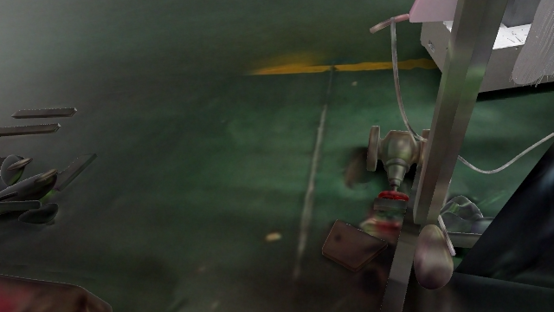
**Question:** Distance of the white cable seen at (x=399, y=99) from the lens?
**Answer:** around 660 mm

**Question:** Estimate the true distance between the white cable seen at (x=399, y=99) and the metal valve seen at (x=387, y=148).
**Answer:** around 419 mm

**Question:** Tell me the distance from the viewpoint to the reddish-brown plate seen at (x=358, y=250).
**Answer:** around 944 mm

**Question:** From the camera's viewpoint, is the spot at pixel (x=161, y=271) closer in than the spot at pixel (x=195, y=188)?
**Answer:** yes

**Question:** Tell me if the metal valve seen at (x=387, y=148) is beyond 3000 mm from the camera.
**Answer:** no

